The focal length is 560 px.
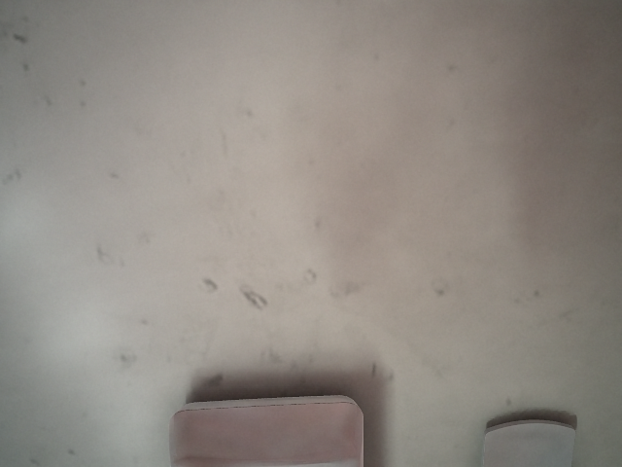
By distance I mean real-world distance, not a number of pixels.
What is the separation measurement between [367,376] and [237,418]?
36mm

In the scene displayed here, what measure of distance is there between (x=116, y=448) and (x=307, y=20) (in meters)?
0.124

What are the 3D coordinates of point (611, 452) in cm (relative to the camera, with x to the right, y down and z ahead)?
(8.7, 6.3, 16.1)

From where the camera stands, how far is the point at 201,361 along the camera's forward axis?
0.147m

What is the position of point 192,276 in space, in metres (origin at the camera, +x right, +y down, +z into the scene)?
(-0.030, 0.011, 0.139)

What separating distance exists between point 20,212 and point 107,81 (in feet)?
0.127

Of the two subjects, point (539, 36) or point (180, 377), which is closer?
point (539, 36)

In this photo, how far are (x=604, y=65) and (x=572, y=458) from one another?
0.109m

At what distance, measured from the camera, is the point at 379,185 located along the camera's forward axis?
13.3 cm

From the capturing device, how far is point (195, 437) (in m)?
0.136

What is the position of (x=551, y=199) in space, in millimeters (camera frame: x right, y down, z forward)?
(58, -8, 135)

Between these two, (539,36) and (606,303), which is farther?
(606,303)

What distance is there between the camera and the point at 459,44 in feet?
0.403

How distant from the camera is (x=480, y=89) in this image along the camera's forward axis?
0.126 metres

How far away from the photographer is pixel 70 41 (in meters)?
0.121

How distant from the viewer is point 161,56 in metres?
0.122

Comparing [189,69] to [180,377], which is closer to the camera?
[189,69]

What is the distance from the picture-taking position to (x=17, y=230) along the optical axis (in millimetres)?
134

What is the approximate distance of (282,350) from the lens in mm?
147

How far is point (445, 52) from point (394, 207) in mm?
37

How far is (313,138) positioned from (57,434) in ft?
0.353
